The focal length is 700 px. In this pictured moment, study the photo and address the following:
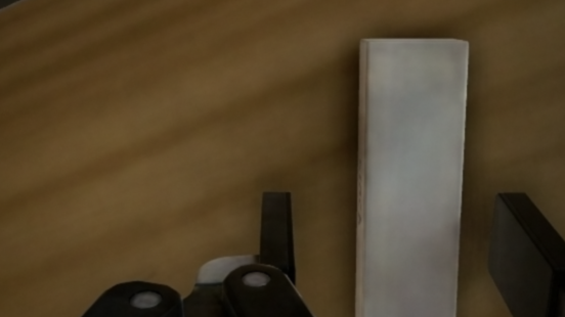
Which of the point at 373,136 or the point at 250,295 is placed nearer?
the point at 250,295

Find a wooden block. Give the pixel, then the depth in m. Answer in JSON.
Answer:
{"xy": [398, 303], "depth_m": 0.169}

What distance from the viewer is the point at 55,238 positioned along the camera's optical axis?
0.593 ft

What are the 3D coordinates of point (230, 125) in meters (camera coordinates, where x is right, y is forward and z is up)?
(-0.013, 0.175, 0.008)

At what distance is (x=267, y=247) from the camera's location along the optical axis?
13.5 cm

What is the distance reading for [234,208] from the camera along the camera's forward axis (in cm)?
17.9

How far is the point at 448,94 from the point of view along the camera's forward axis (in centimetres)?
15.8

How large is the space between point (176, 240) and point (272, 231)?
47 mm

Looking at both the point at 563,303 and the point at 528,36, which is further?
the point at 528,36

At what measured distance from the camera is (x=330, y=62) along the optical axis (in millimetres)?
171

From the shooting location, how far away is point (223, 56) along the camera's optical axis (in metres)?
0.171

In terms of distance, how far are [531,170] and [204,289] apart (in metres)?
0.095

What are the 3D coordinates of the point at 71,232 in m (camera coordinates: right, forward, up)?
(-0.054, 0.180, -0.019)

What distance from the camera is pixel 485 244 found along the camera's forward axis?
0.596 feet

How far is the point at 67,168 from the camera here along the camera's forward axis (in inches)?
6.96

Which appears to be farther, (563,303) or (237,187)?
(237,187)

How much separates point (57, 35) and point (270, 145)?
5.8 centimetres

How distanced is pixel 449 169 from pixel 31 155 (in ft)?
0.339
